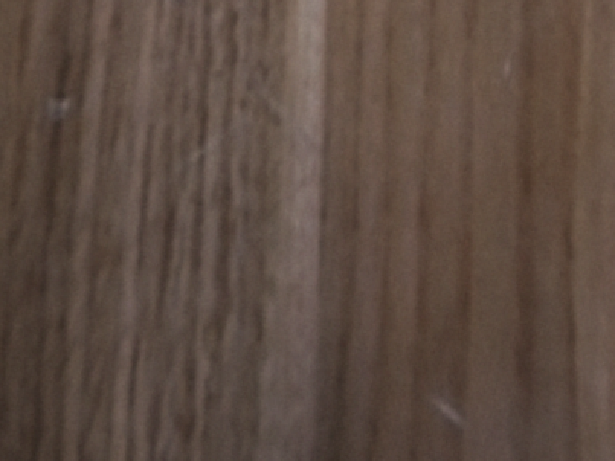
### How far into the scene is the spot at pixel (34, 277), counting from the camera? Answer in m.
0.234 meters

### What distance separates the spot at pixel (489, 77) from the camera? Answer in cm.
25.2 centimeters

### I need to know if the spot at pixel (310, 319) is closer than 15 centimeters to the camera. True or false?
False

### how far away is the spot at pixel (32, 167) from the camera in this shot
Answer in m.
0.240 meters

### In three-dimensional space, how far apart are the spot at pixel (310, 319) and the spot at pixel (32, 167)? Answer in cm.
5.4 centimeters

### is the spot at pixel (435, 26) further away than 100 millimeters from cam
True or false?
True

